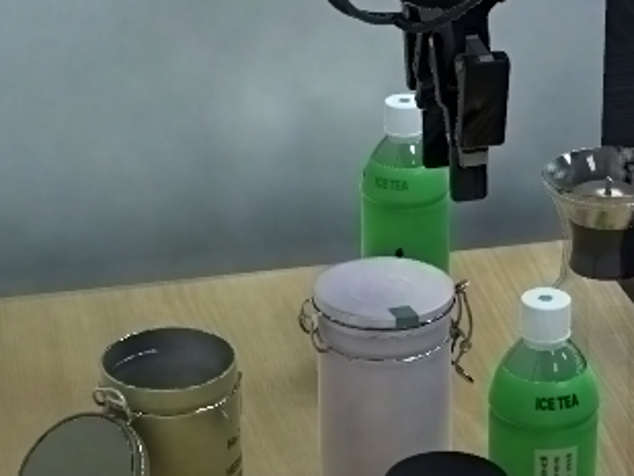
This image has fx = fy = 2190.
the white canister at column 376, row 388 observed depth (metres)	1.40
more distant: the point at column 255, row 468 or the point at column 167, row 411	point at column 255, row 468
measured distance the point at column 265, row 386 to the beige canister at column 159, row 454 (metres)	0.31
the beige canister at column 159, row 454 distance from viewpoint (metres)	1.34
the point at column 255, row 468 to the white canister at column 376, row 388 dist (metres)	0.17
